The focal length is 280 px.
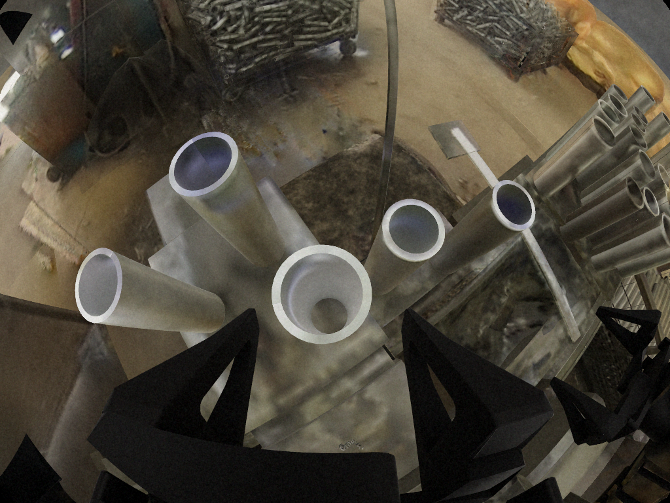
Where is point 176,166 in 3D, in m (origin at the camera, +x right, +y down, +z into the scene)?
(-0.096, -0.052, 0.149)

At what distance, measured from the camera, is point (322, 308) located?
0.289 metres

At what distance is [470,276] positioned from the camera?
37.8 cm

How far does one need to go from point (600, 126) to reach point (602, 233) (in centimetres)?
18.8

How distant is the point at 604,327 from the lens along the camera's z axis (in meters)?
0.837

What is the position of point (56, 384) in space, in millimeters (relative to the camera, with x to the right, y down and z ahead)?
(-540, 257, 317)

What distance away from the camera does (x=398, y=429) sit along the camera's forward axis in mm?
265

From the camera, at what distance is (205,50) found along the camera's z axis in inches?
44.58

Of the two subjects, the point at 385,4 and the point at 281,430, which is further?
the point at 281,430

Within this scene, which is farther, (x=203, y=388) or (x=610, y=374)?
(x=610, y=374)

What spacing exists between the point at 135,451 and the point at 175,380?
23mm

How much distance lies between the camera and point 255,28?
118.9cm

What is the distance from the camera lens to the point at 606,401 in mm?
870

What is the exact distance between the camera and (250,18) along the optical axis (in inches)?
43.48

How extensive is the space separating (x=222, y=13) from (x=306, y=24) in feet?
1.739

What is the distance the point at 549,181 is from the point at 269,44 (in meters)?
1.640

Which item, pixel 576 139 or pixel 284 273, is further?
pixel 576 139
